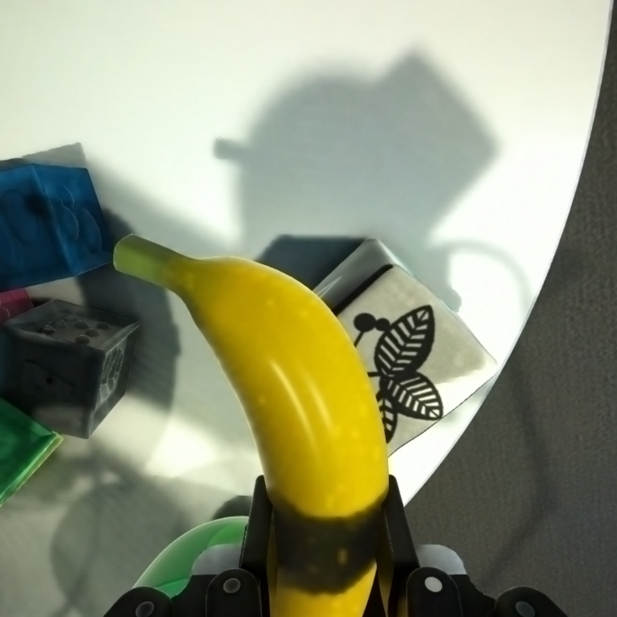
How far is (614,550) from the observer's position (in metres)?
1.247

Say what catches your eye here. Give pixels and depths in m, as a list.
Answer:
- yellow banana [316, 387]: 0.114 m
- grey cube [44, 378]: 0.233 m

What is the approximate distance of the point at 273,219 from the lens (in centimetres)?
26.2

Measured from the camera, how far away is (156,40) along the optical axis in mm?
235

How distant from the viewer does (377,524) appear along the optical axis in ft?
0.431

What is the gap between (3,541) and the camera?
32.5 cm

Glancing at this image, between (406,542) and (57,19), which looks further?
(57,19)

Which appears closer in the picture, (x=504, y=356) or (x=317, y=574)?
(x=317, y=574)

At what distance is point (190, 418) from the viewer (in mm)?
298

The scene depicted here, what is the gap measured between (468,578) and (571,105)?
0.820 ft

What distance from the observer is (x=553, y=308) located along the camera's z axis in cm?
104.9

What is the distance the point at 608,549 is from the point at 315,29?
5.113 feet

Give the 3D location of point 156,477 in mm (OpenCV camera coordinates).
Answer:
(-108, 120, 310)

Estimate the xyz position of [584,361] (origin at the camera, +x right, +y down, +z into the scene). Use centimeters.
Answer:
(68.3, 13.2, 108.8)

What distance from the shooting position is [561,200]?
0.852 ft

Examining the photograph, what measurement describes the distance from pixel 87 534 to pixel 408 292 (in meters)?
0.299

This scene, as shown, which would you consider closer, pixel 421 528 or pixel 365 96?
pixel 365 96

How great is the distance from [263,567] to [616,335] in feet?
4.016
